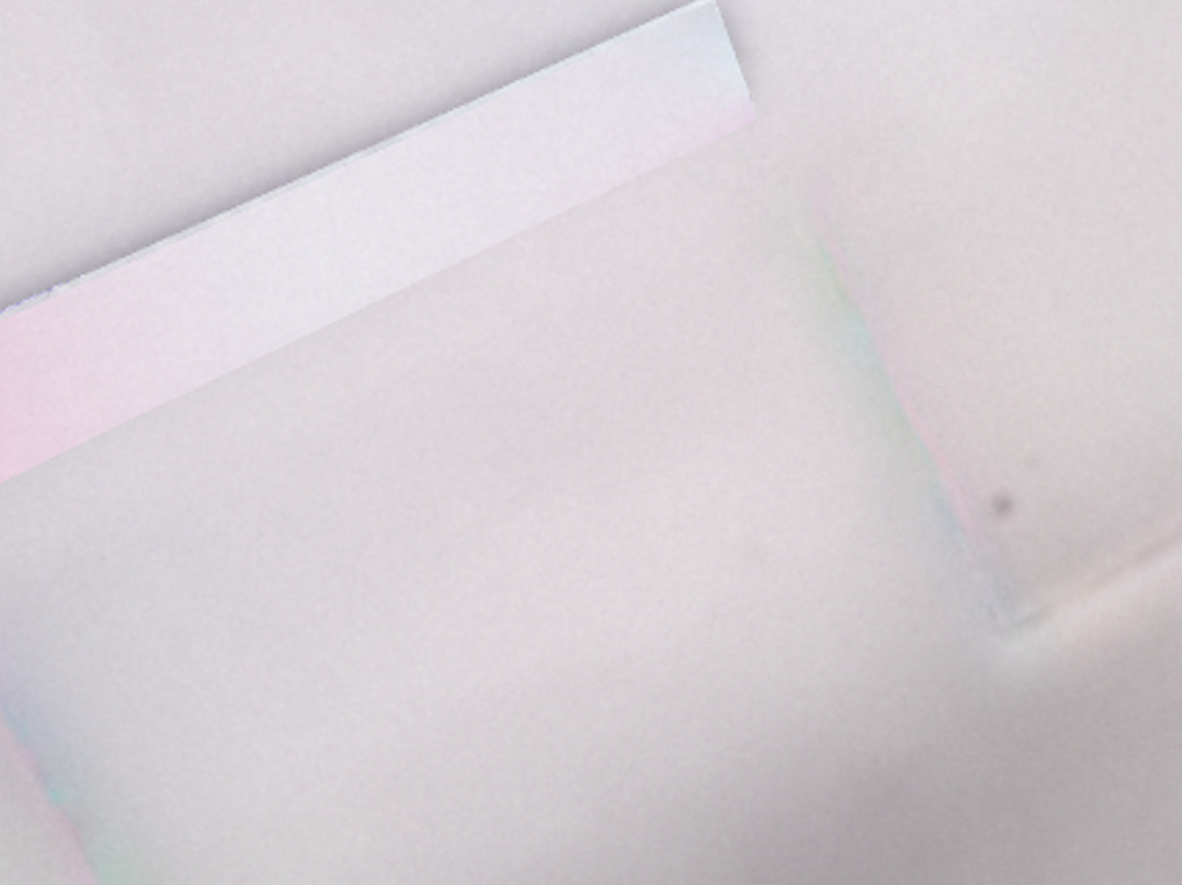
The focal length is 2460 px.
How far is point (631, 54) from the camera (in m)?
0.670
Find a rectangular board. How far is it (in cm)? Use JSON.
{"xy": [151, 334], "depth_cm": 63.8}
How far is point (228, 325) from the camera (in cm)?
64.6
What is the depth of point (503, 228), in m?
0.670
